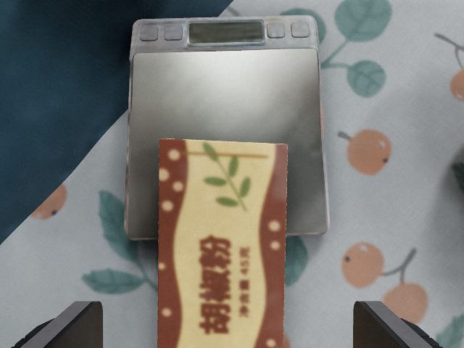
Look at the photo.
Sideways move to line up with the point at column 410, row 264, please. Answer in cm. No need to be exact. Right 10cm.
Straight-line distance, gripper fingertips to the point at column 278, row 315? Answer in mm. Around 51mm.
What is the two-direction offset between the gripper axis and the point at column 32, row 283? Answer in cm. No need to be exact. Left 10cm, down 1cm.
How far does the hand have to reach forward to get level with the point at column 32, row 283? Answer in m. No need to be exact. Around 0.07m.
